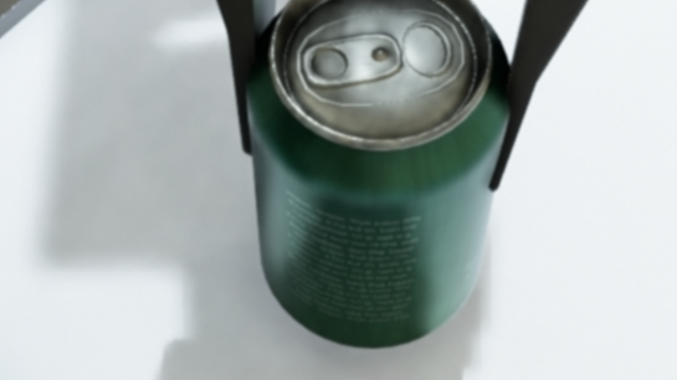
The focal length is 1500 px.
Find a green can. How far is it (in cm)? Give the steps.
Location: (333, 121)
Edge pixels: (252, 151), (497, 157)
Span in pixels = sqrt((497 - 252)^2 + (157 - 151)^2) = 245 px
True span ≈ 6.1 cm
Distance = focal length * true span / span in pixels = 1500 * 6.1 / 245 = 37.3 cm
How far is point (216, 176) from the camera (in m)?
0.509
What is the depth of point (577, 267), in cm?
48.4
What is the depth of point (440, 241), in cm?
39.1
